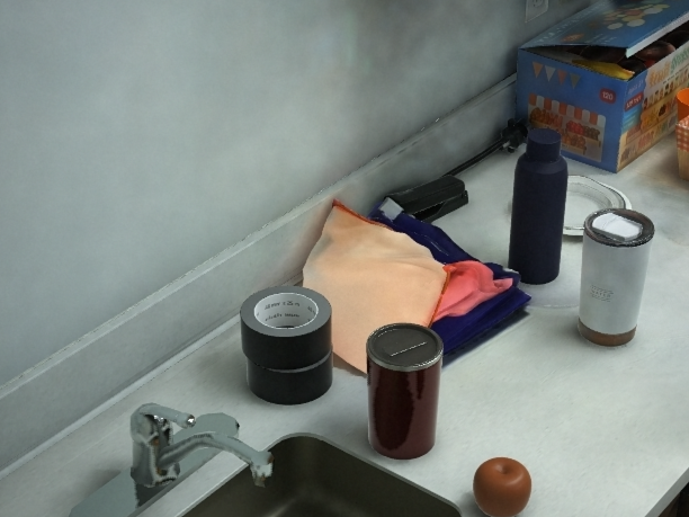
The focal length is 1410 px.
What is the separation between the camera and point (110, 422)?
170.2cm

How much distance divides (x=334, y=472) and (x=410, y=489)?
4.69 inches

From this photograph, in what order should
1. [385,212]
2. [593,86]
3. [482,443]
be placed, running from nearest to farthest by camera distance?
1. [482,443]
2. [385,212]
3. [593,86]

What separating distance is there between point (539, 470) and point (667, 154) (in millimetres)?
831

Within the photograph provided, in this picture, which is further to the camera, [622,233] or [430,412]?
[622,233]

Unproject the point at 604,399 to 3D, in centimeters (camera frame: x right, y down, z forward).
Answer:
(32.1, 17.4, 174.3)

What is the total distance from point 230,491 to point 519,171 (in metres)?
0.581

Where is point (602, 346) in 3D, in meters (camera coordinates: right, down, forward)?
(0.337, 0.115, 1.837)

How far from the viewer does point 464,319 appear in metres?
1.855

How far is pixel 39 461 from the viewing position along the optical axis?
1642 millimetres

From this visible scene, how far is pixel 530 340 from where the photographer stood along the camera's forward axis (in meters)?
1.848

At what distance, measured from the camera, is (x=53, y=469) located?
1.630 m

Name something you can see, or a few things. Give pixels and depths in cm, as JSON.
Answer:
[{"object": "dark blue water bottle", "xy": [526, 247], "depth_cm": 192.8}, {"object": "apple", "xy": [508, 479], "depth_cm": 153.4}, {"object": "white tumbler", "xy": [617, 281], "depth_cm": 177.3}, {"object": "black tape roll", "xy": [279, 308], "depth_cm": 177.1}]

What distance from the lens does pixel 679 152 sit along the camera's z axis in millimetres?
2187

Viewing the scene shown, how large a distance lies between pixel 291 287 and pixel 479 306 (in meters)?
0.269

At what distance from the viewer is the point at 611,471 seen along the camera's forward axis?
5.343ft

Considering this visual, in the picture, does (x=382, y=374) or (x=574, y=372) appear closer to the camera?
(x=382, y=374)

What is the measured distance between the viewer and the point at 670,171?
223.8cm
